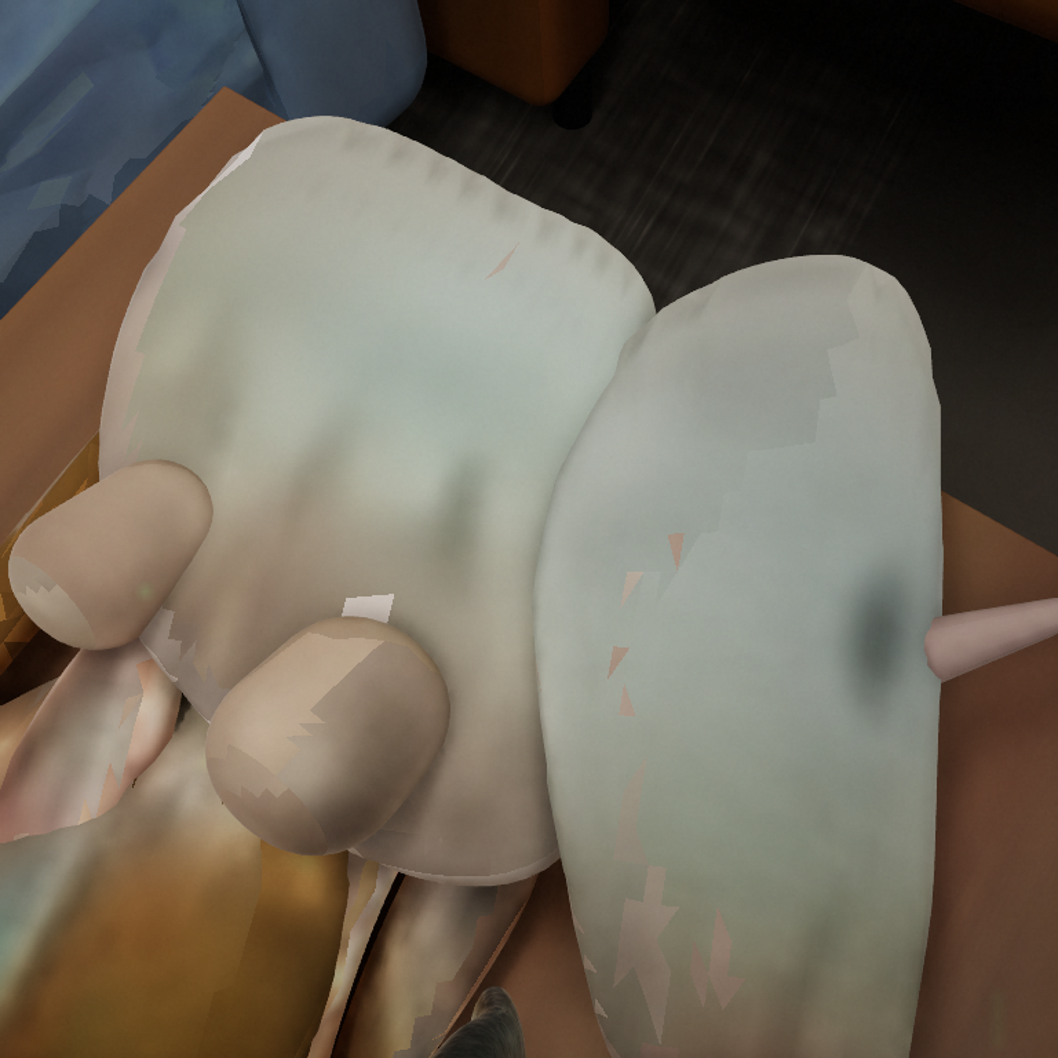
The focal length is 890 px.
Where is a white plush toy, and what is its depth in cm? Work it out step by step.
Location: (346, 470)
Edge pixels: (99, 435), (937, 729)
Span in the image = √((937 − 99)² + (729 − 435)²) = 888 px
Actual span ≈ 18.7 cm
Depth = focal length × actual span ÷ span in the image = 890 × 18.7 ÷ 888 = 18.7 cm
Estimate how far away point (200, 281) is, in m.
0.22
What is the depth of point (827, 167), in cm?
82.6
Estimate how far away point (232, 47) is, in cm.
56.5
